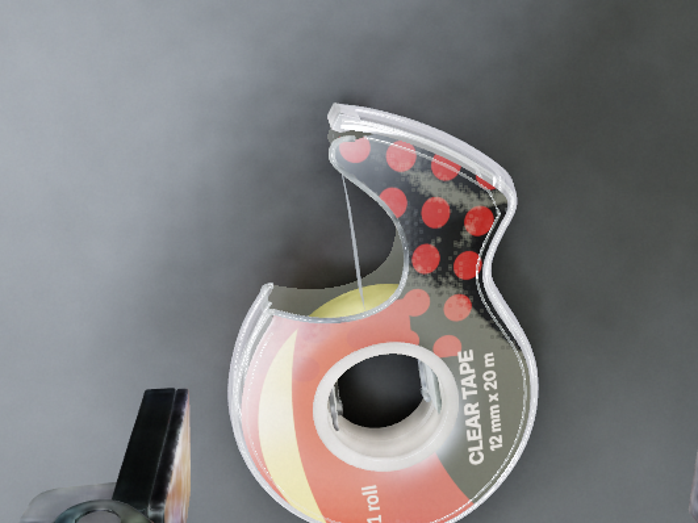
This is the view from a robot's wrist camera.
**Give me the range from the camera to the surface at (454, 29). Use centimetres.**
19.8 cm.

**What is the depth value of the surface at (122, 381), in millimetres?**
216 mm.

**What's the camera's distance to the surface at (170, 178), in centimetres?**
20.2 cm.

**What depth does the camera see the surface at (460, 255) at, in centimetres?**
19.3 cm.

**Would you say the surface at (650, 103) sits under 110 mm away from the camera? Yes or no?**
No.

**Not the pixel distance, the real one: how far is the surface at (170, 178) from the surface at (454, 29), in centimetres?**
6.6 cm.

